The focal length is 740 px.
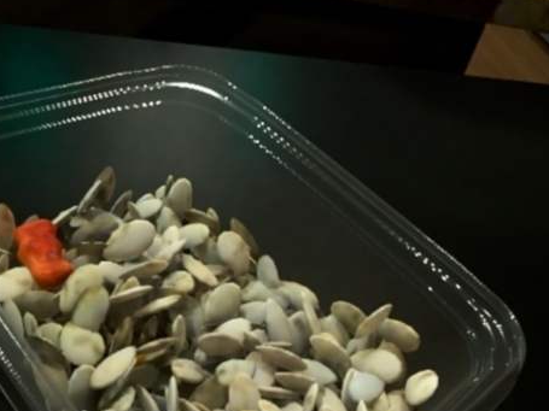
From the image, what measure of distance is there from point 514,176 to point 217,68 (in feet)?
0.627

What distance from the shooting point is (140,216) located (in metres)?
0.282

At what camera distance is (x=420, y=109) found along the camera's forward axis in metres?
0.477

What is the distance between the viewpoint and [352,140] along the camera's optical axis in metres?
0.426

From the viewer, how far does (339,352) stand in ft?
0.798

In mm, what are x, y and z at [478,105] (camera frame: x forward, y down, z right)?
(501, -69, 140)

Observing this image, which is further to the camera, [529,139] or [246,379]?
[529,139]

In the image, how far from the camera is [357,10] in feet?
1.766

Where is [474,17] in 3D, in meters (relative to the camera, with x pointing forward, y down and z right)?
(0.549, -0.141, 0.150)

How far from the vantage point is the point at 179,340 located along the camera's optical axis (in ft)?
0.787

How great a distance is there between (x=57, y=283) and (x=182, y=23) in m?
0.314

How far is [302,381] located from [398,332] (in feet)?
0.138

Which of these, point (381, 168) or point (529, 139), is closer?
point (381, 168)

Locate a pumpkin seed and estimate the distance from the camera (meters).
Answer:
(362,385), 0.239 meters

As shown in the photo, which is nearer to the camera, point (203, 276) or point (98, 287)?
point (98, 287)

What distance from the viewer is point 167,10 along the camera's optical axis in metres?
0.515

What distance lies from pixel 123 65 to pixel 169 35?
105 millimetres

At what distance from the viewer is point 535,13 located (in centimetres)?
55.6
